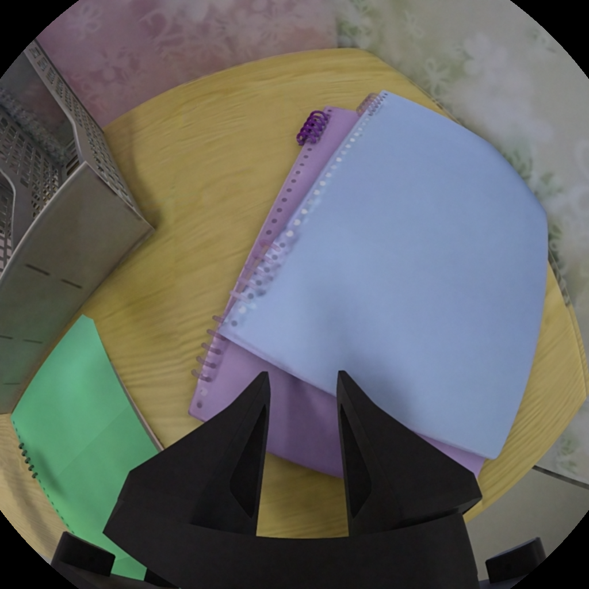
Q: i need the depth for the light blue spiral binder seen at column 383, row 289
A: Close to 148 mm.
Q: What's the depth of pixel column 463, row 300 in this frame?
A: I'd say 143 mm.
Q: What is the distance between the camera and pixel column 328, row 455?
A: It's about 130 mm away.
